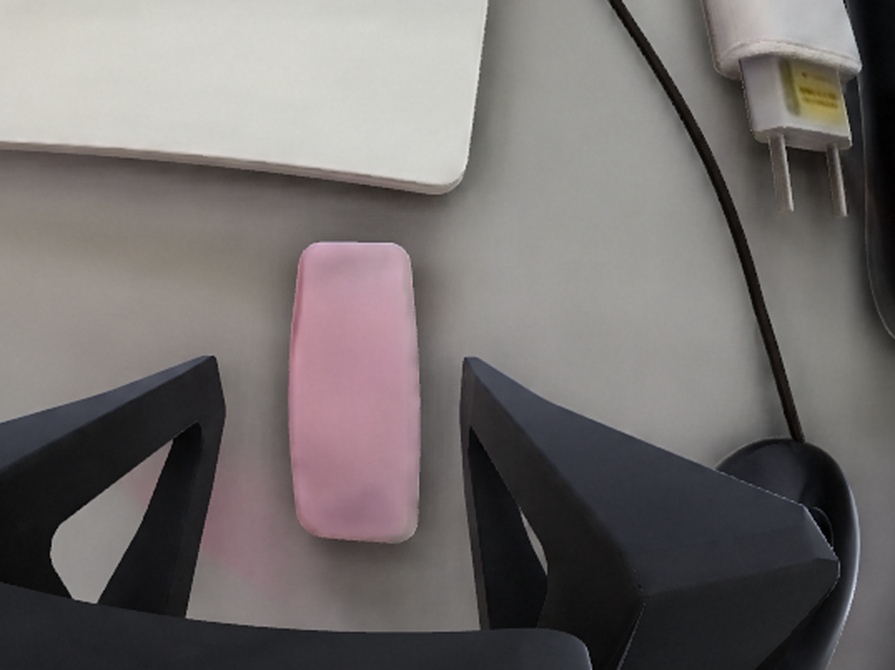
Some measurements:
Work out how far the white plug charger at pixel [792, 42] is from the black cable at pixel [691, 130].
36 mm
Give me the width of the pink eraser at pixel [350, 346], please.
26 mm
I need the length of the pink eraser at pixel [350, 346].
59 mm
